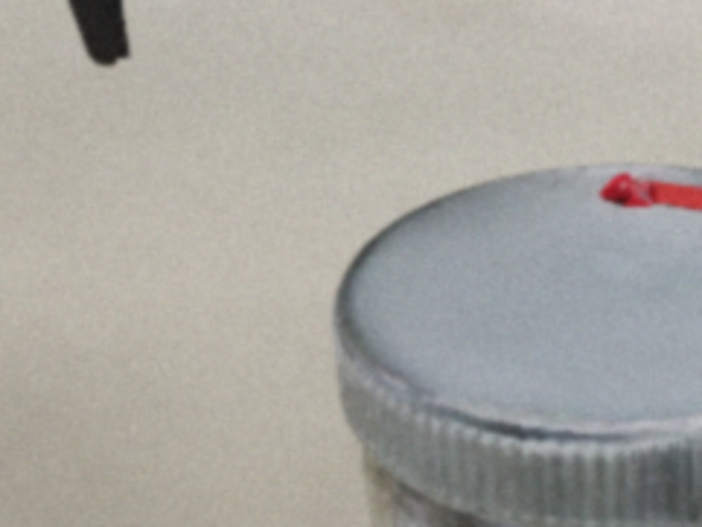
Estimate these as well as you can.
> Quick sanity check: the spot at [339, 266] more than 62 cm out from the camera? Answer in JSON.
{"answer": false}
> Nearer to camera: the spot at [543, 403], or the spot at [123, 423]? Answer in JSON.
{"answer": "spot at [543, 403]"}
> Is the separation between the spot at [246, 321] and the camera under 70 cm? Answer in JSON.
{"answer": true}
> Could you estimate how far the spot at [109, 362] is from the camera (cm)? Answer in JSON.
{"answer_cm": 38.5}
> What depth does the camera see the spot at [120, 525] at (cm)? Answer in JSON.
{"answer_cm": 33.1}
> i need the depth for the spot at [123, 411]
Answer in cm. Answer in JSON.
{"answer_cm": 36.7}
> I want to know how far the spot at [246, 321] is from the spot at [123, 411]. Answer in cm. Answer in JSON.
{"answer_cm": 4.1}
